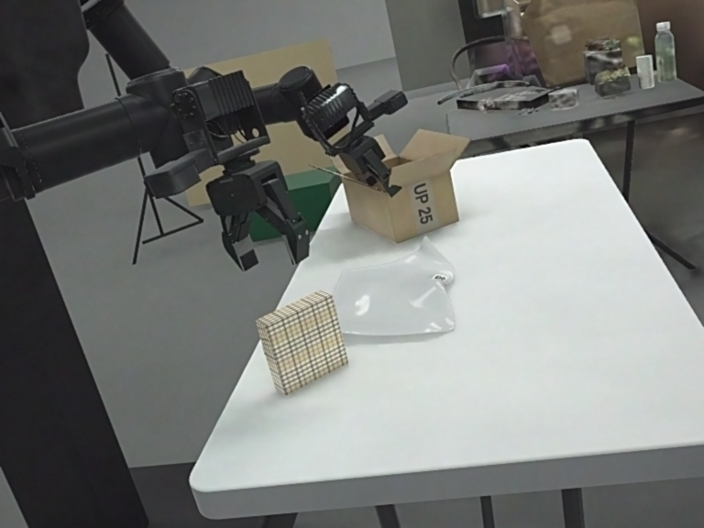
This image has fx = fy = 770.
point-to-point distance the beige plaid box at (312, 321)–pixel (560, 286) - 0.37 m
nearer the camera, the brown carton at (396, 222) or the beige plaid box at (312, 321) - the beige plaid box
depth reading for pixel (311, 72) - 1.39 m
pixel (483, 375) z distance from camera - 0.92 m
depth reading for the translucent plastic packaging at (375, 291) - 1.21 m
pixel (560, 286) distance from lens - 1.10 m
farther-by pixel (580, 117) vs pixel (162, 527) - 0.53 m
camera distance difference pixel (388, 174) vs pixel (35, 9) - 0.19 m
